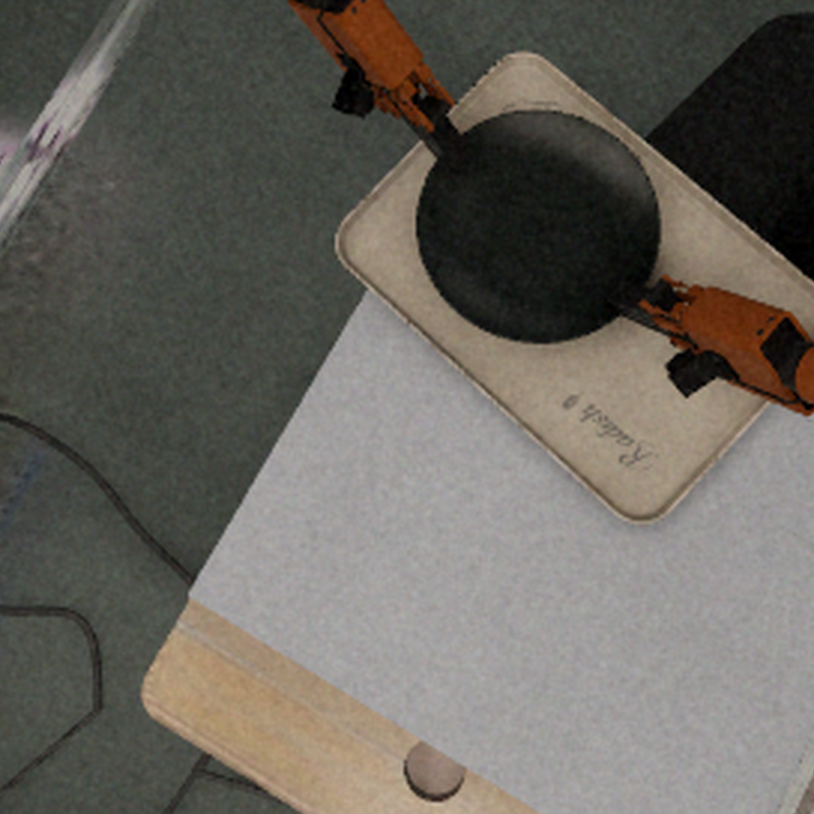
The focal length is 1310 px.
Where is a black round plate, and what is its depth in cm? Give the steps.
Pixel: (549, 249)
Endpoints: (415, 227), (660, 227)
Span in pixels = 660 - 415 = 245 px
Actual span ≈ 20.8 cm
Distance = focal length · actual span / span in pixels = 1310 · 20.8 / 245 = 111.2 cm
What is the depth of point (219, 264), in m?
1.822
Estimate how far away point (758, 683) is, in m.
1.065
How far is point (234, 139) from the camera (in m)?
1.860
